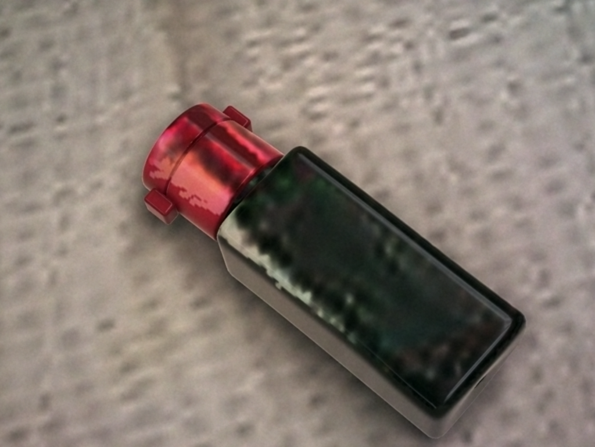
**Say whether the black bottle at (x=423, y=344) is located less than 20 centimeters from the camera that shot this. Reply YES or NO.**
NO

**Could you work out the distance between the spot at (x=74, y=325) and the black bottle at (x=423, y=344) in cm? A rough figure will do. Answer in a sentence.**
My estimate is 10 centimeters.

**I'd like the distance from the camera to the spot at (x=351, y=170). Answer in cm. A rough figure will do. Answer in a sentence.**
The camera is 44 centimeters from the spot at (x=351, y=170).

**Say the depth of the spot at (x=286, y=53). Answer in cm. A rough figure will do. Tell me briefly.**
45 centimeters or so.

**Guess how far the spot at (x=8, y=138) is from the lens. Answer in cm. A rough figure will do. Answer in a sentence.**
That's 45 centimeters.

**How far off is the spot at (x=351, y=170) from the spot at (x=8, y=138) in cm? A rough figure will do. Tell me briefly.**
Around 10 centimeters, point to point.

